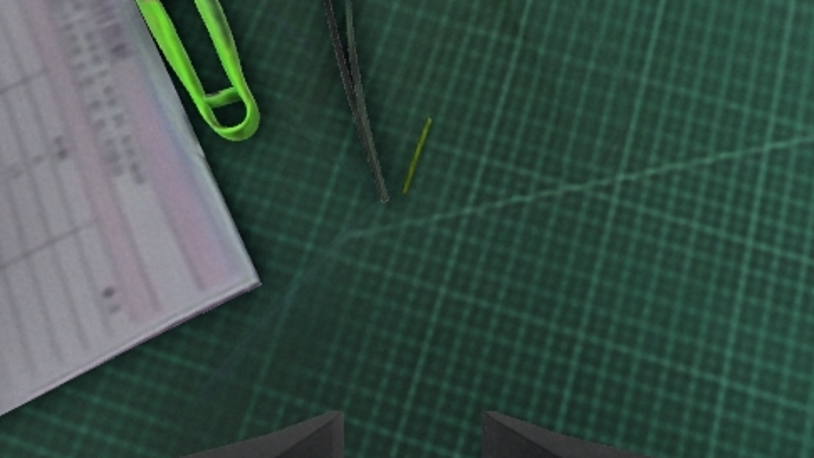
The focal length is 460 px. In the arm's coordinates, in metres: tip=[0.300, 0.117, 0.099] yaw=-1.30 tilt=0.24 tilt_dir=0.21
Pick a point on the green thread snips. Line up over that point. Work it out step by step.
Green thread snips: at (166, 41)
Where the gripper would land: (408, 391)
Offset right in the image ≈ -0.088 m
Offset up in the image ≈ 0.123 m
Image right, in the arm's axes = (cos(yaw), sin(yaw)) = (cos(-1.30), sin(-1.30)) = (0.267, -0.964)
Image up, in the arm's axes = (-sin(yaw), cos(yaw)) = (0.964, 0.267)
Move = offset right · image right + offset up · image up = -0.088 · (0.267, -0.964) + 0.123 · (0.964, 0.267) = (0.095, 0.118) m
Goal = tip + move = (0.300, 0.117) + (0.095, 0.118) = (0.395, 0.235) m
Distance to move = √(0.095² + 0.118²) = 0.151 m
Lined up before moving (within 0.02 m)? 0.151 ≥ 0.02, so no
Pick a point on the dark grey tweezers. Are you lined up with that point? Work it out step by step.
Dark grey tweezers: at (376, 170)
Where the gripper would land: (408, 391)
Offset right in the image ≈ -0.011 m
Offset up in the image ≈ 0.076 m
Image right, in the arm's axes = (cos(yaw), sin(yaw)) = (cos(-1.30), sin(-1.30)) = (0.267, -0.964)
Image up, in the arm's axes = (-sin(yaw), cos(yaw)) = (0.964, 0.267)
Move = offset right · image right + offset up · image up = -0.011 · (0.267, -0.964) + 0.076 · (0.964, 0.267) = (0.070, 0.031) m
Goal = tip + move = (0.300, 0.117) + (0.070, 0.031) = (0.370, 0.148) m
Distance to move = √(0.070² + 0.031²) = 0.077 m
Lined up (within 0.02 m)? 0.077 ≥ 0.02, so no
